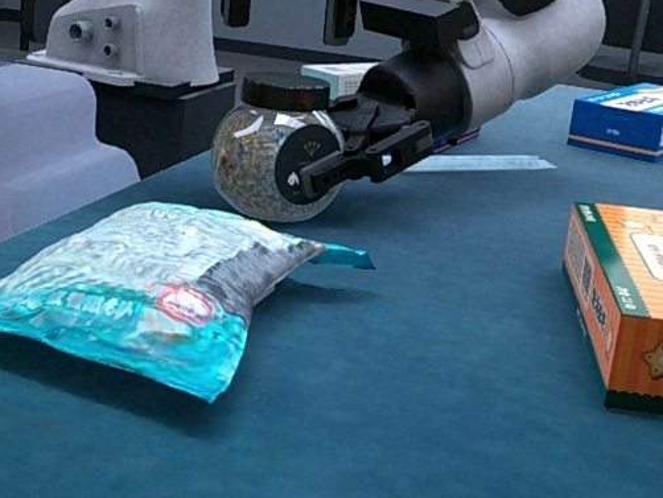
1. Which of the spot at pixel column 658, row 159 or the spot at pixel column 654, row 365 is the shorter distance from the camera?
spot at pixel column 654, row 365
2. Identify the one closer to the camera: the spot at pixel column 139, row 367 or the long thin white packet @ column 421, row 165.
spot at pixel column 139, row 367
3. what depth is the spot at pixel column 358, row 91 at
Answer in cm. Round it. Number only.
93
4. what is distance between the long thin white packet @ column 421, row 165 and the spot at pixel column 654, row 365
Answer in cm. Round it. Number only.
48
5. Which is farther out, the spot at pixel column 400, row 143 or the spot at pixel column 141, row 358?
spot at pixel column 400, row 143
